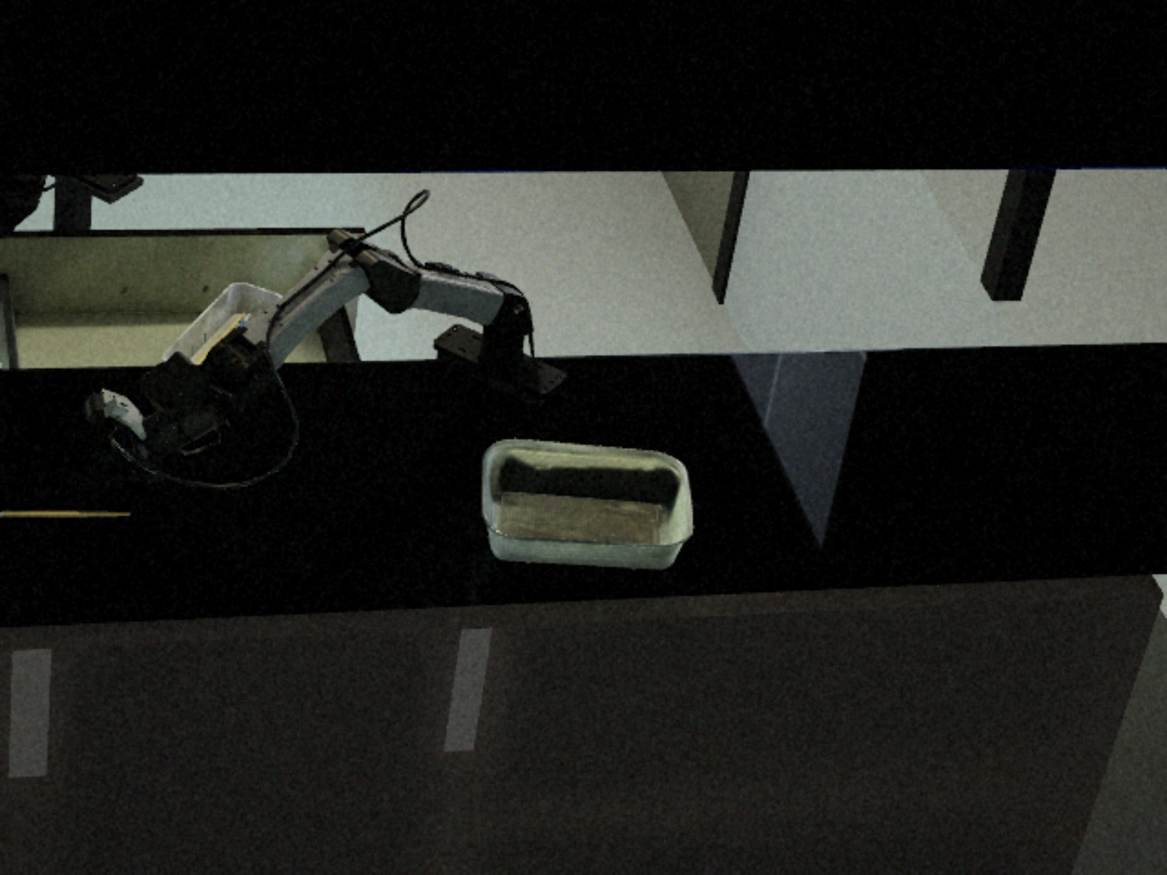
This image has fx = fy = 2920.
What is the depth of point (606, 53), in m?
3.403
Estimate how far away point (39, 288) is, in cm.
457.9
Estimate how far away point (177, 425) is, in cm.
387.4
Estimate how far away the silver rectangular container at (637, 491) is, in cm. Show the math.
Physical span ≈ 28.9 cm
Edges: (481, 498), (692, 512)
Apparent span = √((692 - 481)² + (512 - 498)²) = 211 px
Distance from the camera = focal length · physical span / apparent span = 2920 · 28.9 / 211 = 399.9 cm
